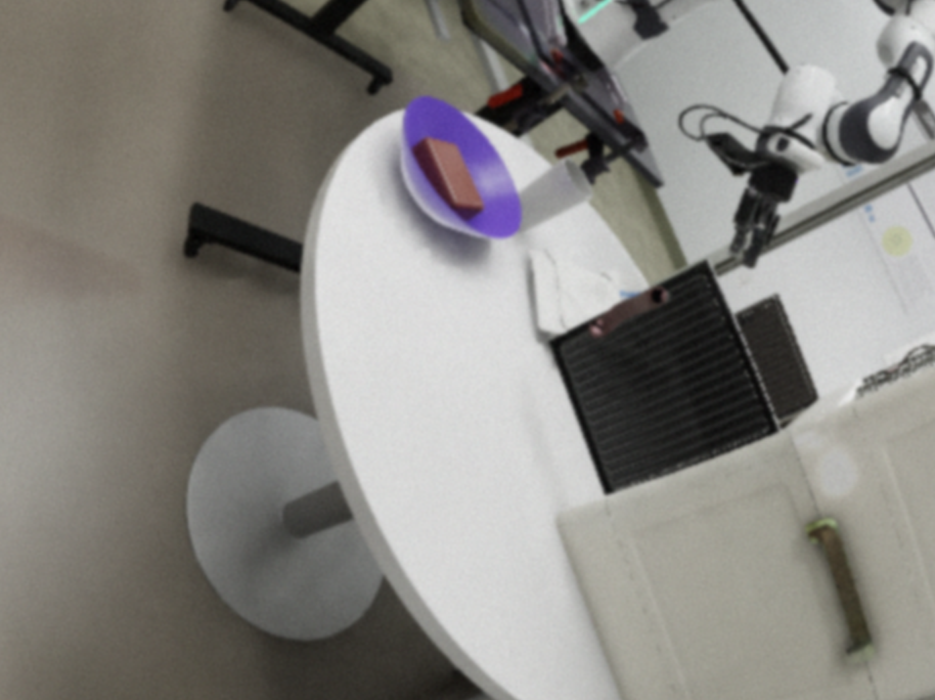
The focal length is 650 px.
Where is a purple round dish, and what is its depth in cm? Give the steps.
Location: (434, 111)
Edges: (403, 121), (515, 233)
Apparent size = sqrt((515 - 403)^2 + (233 - 121)^2) = 158 px
Actual size ≈ 18.9 cm
Distance = focal length * actual size / apparent size = 650 * 18.9 / 158 = 77.8 cm
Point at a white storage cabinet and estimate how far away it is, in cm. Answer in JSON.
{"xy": [731, 488], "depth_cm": 57.2}
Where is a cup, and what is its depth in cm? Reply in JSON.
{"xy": [561, 183], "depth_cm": 81.9}
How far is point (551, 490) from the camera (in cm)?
69.6
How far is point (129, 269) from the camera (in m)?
1.152
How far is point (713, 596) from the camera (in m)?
0.583
